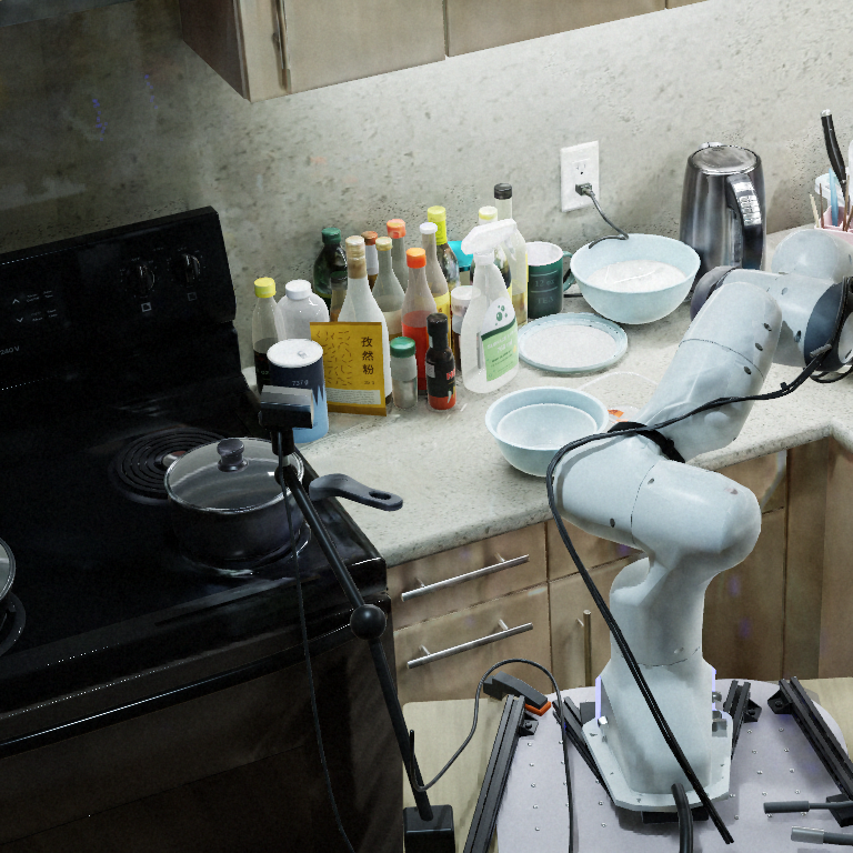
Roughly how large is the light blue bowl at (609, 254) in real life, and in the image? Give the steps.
Actual size: about 19.8 cm
Edge pixels: (575, 279), (694, 279)
Apparent size = 694 - 575 = 119 px
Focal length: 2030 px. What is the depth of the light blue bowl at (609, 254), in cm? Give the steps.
Depth = focal length * actual size / apparent size = 2030 * 19.8 / 119 = 337.8 cm
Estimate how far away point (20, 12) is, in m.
2.492
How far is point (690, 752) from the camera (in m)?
2.391
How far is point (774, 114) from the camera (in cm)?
358.8
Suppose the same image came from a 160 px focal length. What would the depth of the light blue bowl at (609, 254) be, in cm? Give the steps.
Depth = focal length * actual size / apparent size = 160 * 19.8 / 119 = 26.6 cm
